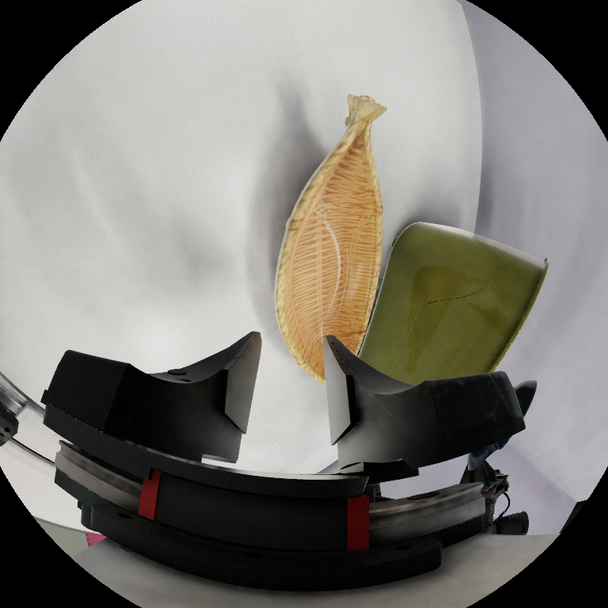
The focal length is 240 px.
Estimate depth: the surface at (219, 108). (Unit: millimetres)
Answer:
The camera is 105 mm from the surface at (219, 108).
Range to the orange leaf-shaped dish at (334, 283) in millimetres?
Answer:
Depth: 229 mm.
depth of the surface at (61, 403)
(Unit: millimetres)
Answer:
About 24 mm.
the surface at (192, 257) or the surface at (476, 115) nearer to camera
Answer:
Pretty sure it's the surface at (192, 257).
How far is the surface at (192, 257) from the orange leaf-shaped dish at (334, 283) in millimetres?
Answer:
~133 mm
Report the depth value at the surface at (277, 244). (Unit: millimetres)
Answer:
Depth: 181 mm.
